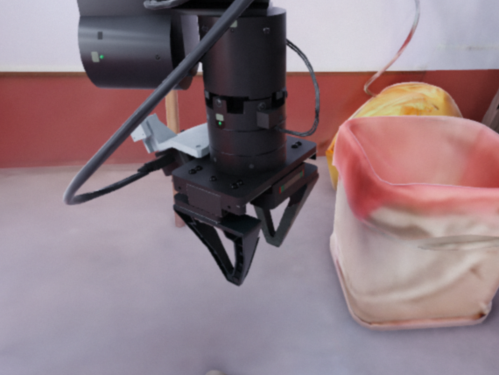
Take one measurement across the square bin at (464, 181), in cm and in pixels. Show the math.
Physical size: about 27.2 cm
Opposite edges: (444, 115), (444, 326)
Size in the image = 326 - 115 = 211 px
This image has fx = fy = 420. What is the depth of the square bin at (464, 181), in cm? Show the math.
Depth = focal length * physical size / size in the image = 420 * 27.2 / 211 = 54.1 cm
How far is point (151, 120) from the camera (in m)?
0.339
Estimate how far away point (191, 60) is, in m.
0.159
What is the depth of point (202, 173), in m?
0.297
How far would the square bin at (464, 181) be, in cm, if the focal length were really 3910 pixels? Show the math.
Depth = focal length * physical size / size in the image = 3910 * 27.2 / 211 = 504.0 cm
